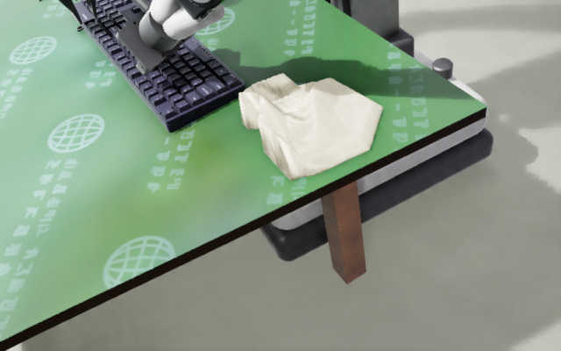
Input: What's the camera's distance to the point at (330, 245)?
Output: 106.8 centimeters.
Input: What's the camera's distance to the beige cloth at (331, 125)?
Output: 75.2 centimeters.
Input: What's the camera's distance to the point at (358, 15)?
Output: 107.1 centimeters.
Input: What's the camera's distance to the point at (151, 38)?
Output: 79.7 centimeters.
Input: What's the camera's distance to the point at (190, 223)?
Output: 70.2 centimeters.
